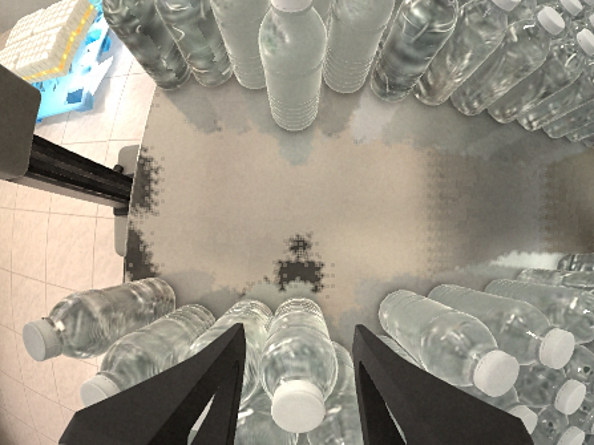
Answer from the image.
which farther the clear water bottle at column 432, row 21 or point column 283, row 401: the clear water bottle at column 432, row 21
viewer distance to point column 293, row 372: 158 mm
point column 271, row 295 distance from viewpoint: 344 mm
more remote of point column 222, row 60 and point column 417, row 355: point column 222, row 60
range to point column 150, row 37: 250 mm
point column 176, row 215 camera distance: 352 mm
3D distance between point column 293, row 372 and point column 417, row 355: 114 mm
